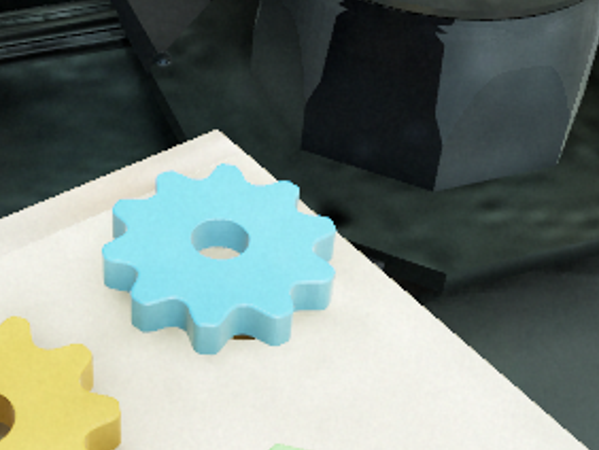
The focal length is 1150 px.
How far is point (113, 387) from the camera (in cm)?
23.7
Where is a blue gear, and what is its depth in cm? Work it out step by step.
Position in the image: (175, 236)
Edge pixels: (102, 258), (331, 258)
Size in the image = 331 - 102 = 229 px
Actual size ≈ 5.3 cm
Depth = focal length · actual size / size in the image = 1150 · 5.3 / 229 = 26.6 cm
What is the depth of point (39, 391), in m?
0.225
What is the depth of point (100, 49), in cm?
56.8
